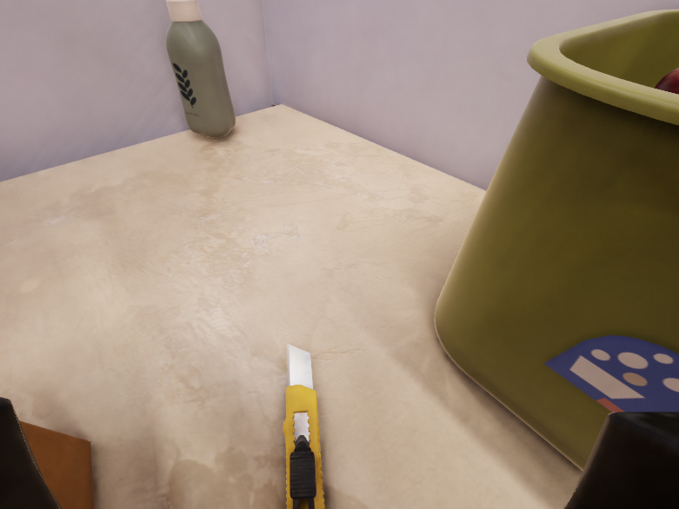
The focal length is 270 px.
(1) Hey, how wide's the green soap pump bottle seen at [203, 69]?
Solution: approx. 2.9 inches
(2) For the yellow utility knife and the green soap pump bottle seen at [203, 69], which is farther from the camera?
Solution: the green soap pump bottle
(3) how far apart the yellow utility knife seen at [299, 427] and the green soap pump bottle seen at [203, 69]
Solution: approx. 18.7 inches
